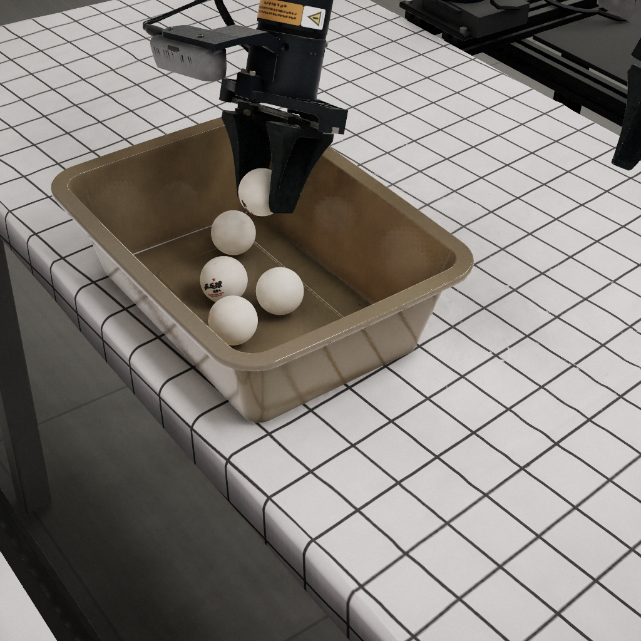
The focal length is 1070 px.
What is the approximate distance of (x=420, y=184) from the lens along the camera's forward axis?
1.062m

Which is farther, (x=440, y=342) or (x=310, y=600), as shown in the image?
(x=310, y=600)

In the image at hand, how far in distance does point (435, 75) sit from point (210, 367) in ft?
1.960

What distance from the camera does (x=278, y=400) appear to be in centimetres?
78.2

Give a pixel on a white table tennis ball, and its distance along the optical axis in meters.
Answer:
(222, 277), 0.872 meters

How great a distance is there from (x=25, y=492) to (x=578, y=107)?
3.318ft

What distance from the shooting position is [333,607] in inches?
27.63

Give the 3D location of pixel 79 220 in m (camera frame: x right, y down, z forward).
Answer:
(-0.188, -0.078, 0.837)

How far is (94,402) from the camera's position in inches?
74.28

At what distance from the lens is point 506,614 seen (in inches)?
26.37

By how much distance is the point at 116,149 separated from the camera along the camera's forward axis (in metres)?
1.097

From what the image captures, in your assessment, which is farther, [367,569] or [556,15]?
[556,15]

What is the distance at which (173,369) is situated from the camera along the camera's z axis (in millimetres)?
838

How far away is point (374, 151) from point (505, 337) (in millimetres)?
313

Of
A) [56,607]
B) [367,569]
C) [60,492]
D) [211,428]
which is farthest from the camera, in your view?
[60,492]

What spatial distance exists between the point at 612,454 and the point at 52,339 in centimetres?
142.9

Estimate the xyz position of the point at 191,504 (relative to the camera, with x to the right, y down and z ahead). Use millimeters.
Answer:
(-206, 294, 1711)

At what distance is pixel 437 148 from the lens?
1120 millimetres
